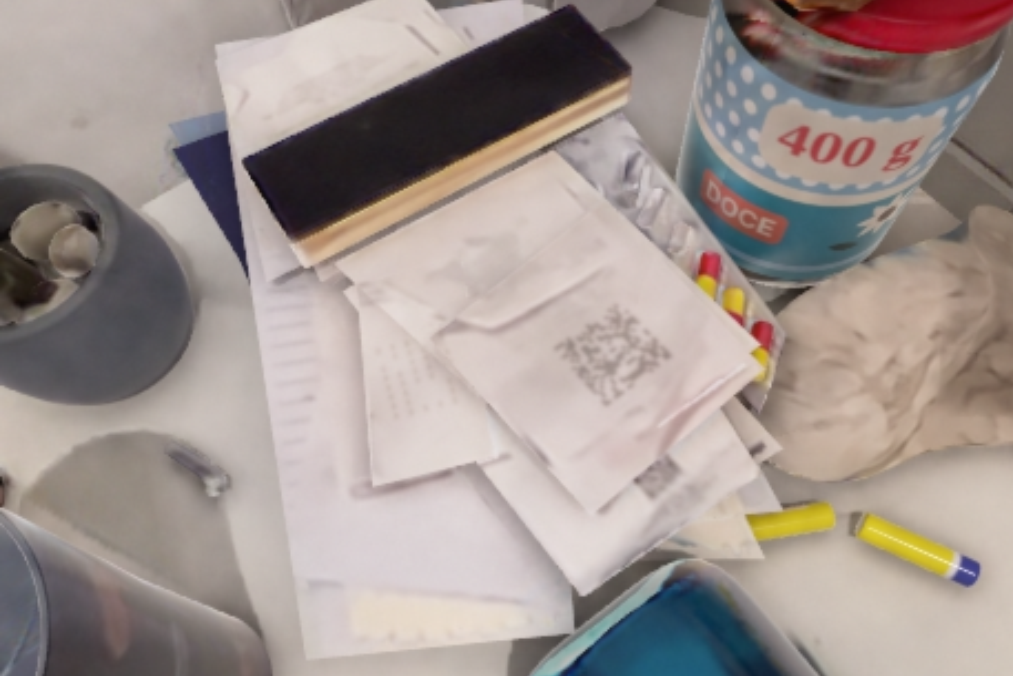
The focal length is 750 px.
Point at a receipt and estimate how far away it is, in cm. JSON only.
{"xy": [615, 393], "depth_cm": 23.6}
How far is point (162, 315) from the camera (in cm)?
28.3
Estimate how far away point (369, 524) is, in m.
0.24
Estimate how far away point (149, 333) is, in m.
0.28
